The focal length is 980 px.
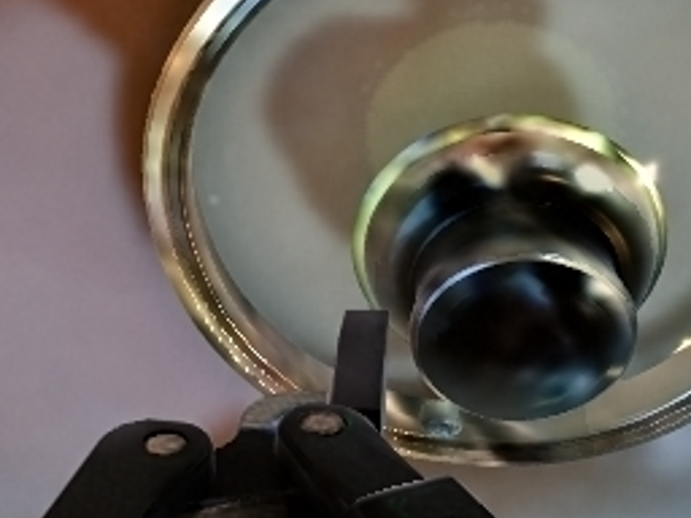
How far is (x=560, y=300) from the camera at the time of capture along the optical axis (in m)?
0.175

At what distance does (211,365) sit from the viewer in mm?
266

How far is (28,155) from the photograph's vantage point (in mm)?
224

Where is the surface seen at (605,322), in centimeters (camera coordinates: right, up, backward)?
(4.8, -1.2, -17.8)

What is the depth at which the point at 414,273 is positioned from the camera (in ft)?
0.644

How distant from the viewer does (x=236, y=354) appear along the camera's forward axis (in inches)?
9.32

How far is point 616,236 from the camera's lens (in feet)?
0.621

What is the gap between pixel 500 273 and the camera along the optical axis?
173 millimetres

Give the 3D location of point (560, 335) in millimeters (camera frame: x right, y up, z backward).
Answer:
(39, -14, -179)

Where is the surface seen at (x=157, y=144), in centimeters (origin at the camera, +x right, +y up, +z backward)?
(-3.8, 2.4, -20.2)

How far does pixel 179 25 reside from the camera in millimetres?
204

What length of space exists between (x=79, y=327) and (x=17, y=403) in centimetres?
3.5

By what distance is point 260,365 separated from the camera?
9.49 inches
